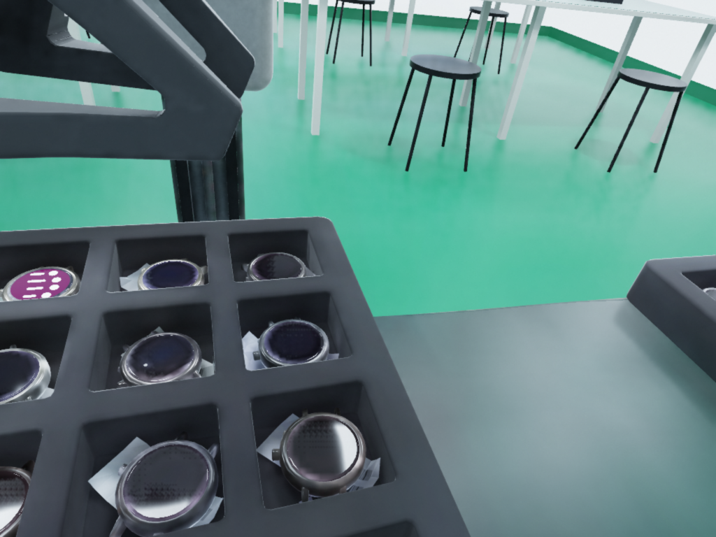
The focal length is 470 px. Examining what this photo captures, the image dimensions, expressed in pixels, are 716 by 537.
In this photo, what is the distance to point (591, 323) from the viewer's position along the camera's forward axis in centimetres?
35.1

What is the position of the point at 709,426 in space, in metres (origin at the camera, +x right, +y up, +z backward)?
(0.213, -0.096, -0.285)

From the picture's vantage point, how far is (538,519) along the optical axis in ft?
0.744

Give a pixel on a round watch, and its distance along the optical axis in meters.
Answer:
(181, 489), 0.195 meters

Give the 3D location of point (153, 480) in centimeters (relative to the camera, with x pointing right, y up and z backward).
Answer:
(-8.6, -8.9, -19.7)

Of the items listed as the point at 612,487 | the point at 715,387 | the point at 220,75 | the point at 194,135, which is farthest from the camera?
the point at 715,387

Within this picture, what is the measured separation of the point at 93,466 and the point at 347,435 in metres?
0.116

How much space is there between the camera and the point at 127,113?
0.100m

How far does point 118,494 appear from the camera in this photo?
0.628ft

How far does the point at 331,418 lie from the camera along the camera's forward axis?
23.1cm

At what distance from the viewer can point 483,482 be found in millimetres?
239

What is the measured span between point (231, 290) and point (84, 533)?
13.6 centimetres

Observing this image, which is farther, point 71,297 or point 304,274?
point 304,274

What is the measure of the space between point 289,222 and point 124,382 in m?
0.160

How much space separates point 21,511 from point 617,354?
345 mm

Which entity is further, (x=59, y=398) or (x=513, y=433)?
(x=513, y=433)

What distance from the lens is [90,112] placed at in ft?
0.319

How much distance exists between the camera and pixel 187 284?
29.9 centimetres
